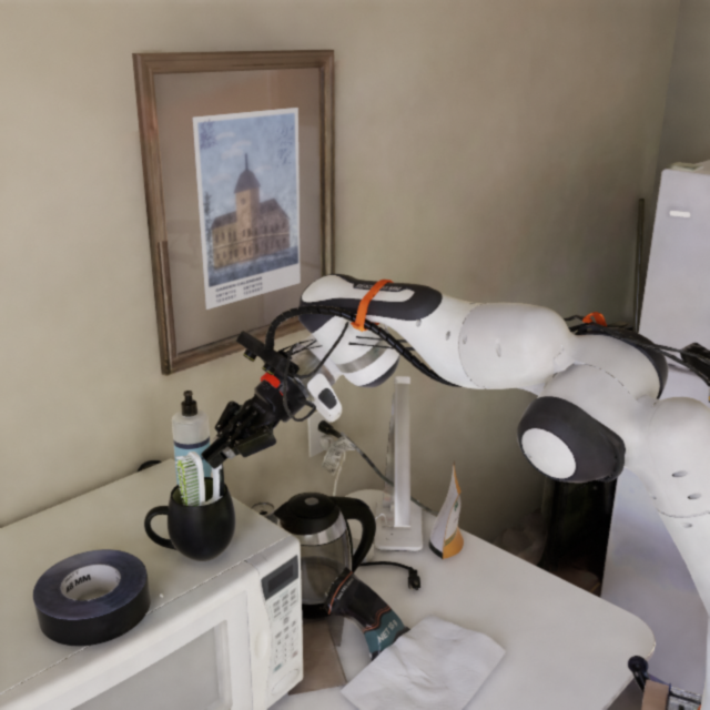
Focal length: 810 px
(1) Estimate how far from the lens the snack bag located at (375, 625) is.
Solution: about 1.49 m
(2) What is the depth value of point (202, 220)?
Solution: about 1.49 m
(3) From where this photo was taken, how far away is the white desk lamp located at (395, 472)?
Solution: about 1.68 m
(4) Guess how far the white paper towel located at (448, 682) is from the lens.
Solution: about 1.44 m
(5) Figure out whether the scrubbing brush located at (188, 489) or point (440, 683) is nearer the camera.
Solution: the scrubbing brush located at (188, 489)
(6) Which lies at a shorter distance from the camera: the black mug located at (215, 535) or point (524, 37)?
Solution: the black mug located at (215, 535)
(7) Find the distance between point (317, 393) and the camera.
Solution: about 1.25 m
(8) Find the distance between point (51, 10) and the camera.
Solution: about 1.20 m
